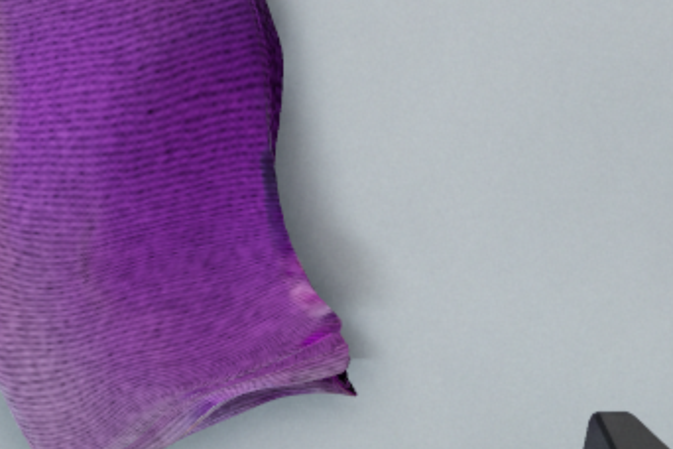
Is pixel (475, 38) left or right of the robot hand?
Answer:
Pretty sure it's right.
The purple cloth at pixel (164, 304) sideways from the fingers: how far (cm)?
Answer:
0.8 cm left or so.
In gripper-forward terms, how far away is the purple cloth at pixel (164, 304) from the tips (cm)?
Answer:
Something like 15.4 cm.
Would the gripper still be short of pixel (475, 38) after advancing 9.4 cm in the direction it points?
Answer:
Yep
